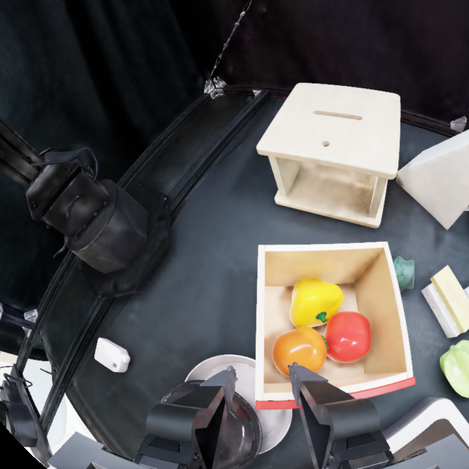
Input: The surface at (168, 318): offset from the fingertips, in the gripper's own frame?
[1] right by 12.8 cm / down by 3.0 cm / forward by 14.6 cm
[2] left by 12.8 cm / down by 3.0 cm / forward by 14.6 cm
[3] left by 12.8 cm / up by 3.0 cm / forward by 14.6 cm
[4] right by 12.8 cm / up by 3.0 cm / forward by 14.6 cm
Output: 2
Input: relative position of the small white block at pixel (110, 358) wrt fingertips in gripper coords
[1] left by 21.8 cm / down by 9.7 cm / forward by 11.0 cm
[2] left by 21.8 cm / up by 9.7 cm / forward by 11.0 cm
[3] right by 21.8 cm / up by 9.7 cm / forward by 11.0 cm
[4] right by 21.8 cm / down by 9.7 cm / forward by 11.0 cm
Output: 1
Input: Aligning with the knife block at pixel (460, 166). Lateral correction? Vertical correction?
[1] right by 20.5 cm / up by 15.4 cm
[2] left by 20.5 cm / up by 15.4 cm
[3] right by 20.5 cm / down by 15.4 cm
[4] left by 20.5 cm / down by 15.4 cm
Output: 1
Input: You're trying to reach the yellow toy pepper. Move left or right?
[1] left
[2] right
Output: 2
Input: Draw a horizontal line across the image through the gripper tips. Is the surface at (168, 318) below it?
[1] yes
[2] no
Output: 2
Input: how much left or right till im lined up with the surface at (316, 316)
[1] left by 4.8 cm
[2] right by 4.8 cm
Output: 2
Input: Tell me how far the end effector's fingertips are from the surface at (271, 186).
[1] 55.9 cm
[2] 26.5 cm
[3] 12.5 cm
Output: 2
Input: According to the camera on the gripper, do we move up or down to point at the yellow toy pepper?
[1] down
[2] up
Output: 2
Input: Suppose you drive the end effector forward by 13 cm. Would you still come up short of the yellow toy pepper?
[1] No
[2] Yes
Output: 1
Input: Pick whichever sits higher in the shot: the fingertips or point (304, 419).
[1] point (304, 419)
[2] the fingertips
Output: 2
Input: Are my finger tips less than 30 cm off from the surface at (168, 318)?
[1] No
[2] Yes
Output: 2
